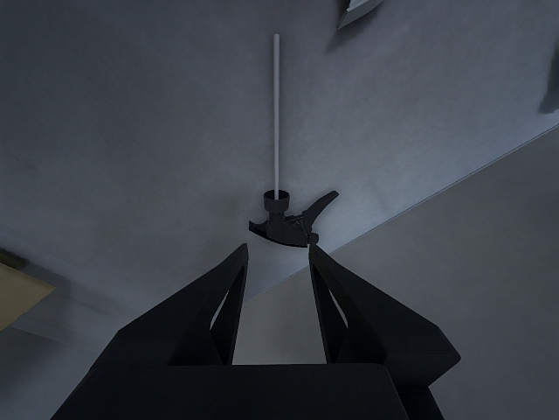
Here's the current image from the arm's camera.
Say the depth of the black trigger sprayer seen at (x=286, y=226). Reply in plain English.
Answer: The camera is 0.188 meters from the black trigger sprayer seen at (x=286, y=226).
How far apart, point to point, are the black trigger sprayer seen at (x=286, y=226) and point (x=313, y=177)? Reply in plain English.
Answer: They're about 0.062 meters apart.
From this vantage point, how far off is point (x=60, y=241)? Reply in plain English.
Answer: The camera is 0.222 meters from point (x=60, y=241).
Tell me the distance from the viewpoint to point (x=10, y=322). Reply in plain English.
Answer: Looks like 0.200 meters.
